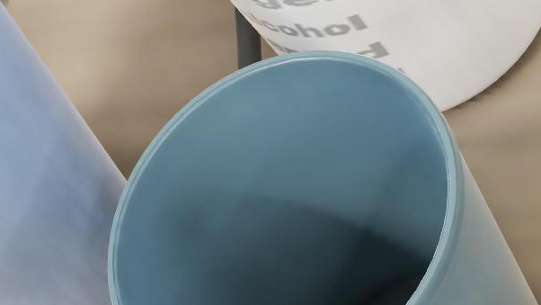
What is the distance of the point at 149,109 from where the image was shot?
0.597 m

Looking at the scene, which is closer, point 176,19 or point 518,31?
point 518,31

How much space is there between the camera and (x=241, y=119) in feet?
1.587

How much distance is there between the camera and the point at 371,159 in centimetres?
49.6

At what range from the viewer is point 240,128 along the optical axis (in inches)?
19.10

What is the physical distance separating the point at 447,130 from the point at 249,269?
77 millimetres

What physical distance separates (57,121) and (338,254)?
70mm

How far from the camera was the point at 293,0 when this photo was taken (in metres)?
0.511

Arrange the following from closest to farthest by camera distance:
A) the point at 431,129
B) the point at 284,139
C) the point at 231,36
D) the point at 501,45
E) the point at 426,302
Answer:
the point at 426,302 < the point at 431,129 < the point at 284,139 < the point at 501,45 < the point at 231,36

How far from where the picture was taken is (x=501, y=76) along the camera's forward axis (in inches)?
21.60

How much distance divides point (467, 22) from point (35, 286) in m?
0.117

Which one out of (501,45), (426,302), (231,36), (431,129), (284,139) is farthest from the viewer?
(231,36)

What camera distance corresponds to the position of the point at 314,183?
19.80 inches

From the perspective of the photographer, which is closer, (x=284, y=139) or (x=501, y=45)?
(x=284, y=139)

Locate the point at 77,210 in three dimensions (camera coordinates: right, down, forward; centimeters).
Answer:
(-4.4, 1.3, 52.4)

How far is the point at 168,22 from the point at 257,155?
4.86 inches

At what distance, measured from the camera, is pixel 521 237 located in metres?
0.529

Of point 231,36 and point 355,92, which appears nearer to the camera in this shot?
point 355,92

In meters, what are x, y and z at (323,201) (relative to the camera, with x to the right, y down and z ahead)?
(0.012, 0.011, 0.508)

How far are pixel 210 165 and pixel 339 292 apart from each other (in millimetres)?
57

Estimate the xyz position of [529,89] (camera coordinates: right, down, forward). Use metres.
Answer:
(0.062, -0.015, 0.547)

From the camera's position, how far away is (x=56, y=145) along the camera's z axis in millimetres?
512

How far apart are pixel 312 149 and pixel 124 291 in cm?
5.7
